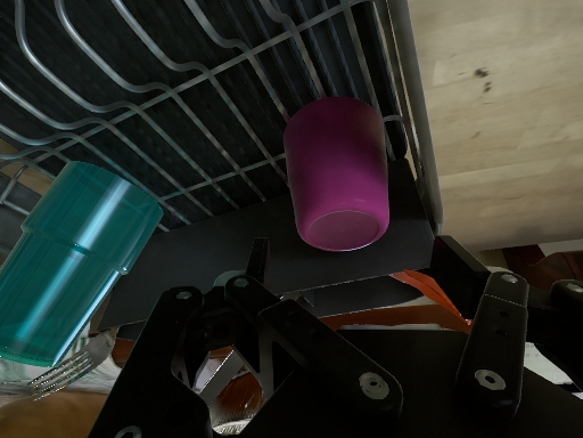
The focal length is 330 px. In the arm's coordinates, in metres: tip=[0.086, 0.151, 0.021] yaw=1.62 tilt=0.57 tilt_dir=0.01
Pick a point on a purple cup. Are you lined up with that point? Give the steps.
Purple cup: pixel (328, 146)
Where the gripper would land: (343, 207)
Offset right in the picture ≈ -0.007 m
Offset up in the picture ≈ 0.008 m
Picture right, in the arm's axes = (cos(yaw), sin(yaw)) = (cos(1.62), sin(1.62)) = (-0.049, 0.999)
Picture up, in the arm's axes = (-sin(yaw), cos(yaw)) = (-0.999, -0.049)
Move = offset right × picture right + offset up × picture up = -0.007 × (-0.049, 0.999) + 0.008 × (-0.999, -0.049) = (-0.008, -0.007) m
New position = tip + move = (0.086, 0.151) + (-0.008, -0.007) = (0.078, 0.144) m
Distance to move = √((-0.008)² + (-0.007)²) = 0.011 m
Lined up (within 0.02 m)? 0.011 < 0.02, so yes
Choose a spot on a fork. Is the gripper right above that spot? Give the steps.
Fork: pixel (99, 354)
Where the gripper would land: (343, 207)
Offset right in the picture ≈ -0.205 m
Offset up in the picture ≈ -0.168 m
Picture right, in the arm's axes = (cos(yaw), sin(yaw)) = (cos(1.62), sin(1.62)) = (-0.049, 0.999)
Picture up, in the arm's axes = (-sin(yaw), cos(yaw)) = (-0.999, -0.049)
Move = offset right × picture right + offset up × picture up = -0.205 × (-0.049, 0.999) + (-0.168) × (-0.999, -0.049) = (0.178, -0.197) m
New position = tip + move = (0.086, 0.151) + (0.178, -0.197) = (0.264, -0.046) m
Distance to move = √(0.178² + (-0.197)²) = 0.266 m
Lined up (within 0.02 m)? 0.266 ≥ 0.02, so no
